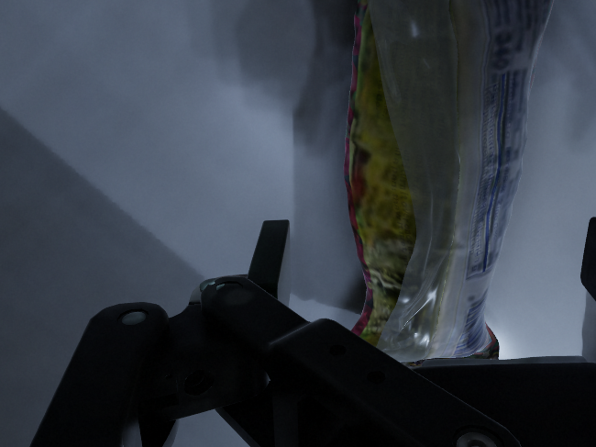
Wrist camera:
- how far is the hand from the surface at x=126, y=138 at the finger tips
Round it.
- Something like 11 cm.
